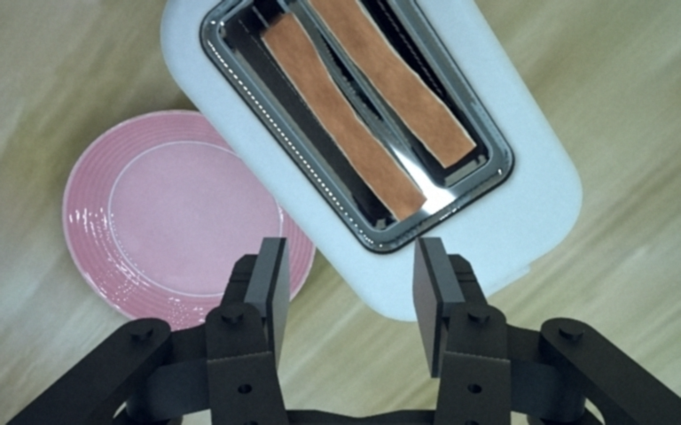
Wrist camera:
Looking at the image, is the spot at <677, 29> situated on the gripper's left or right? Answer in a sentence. The lateral correction needed for the spot at <677, 29> is to the right.
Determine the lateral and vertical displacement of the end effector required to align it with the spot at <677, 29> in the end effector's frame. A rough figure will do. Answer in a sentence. The in-plane displacement from the gripper axis to the spot at <677, 29> amounts to 23 cm to the right and 3 cm up.
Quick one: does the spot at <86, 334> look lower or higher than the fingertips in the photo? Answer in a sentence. The spot at <86, 334> is lower in the photo.
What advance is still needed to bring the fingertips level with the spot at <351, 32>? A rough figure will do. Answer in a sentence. The spot at <351, 32> lies ahead of the gripper tips, along the gripper axis, by 11 cm.
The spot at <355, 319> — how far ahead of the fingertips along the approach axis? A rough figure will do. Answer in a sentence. To be level with the spot at <355, 319>, the gripper must still advance 29 cm.
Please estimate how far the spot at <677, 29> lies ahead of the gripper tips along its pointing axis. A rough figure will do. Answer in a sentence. Along where the gripper points, the separation between its tips and the spot at <677, 29> is 29 cm.
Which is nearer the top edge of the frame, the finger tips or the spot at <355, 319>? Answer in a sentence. The finger tips are closer to the top edge than the spot at <355, 319>.
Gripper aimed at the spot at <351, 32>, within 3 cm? no
